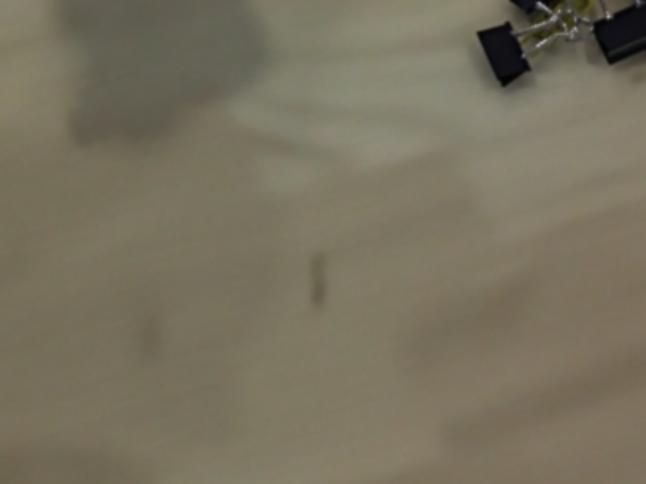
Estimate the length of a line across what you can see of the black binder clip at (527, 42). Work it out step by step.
Physical size ≈ 3.2 cm
Endpoints: (487, 60), (577, 20)
Size in the image = sqrt((577 - 487)^2 + (60 - 20)^2) = 98 px
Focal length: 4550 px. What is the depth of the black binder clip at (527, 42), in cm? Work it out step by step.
Depth = focal length * physical size / size in the image = 4550 * 3.2 / 98 = 148.6 cm
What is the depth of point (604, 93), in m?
1.517
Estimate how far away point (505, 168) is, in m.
1.502
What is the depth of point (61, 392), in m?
1.462
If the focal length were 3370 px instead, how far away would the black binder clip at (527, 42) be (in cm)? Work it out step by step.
Depth = focal length * physical size / size in the image = 3370 * 3.2 / 98 = 110.0 cm
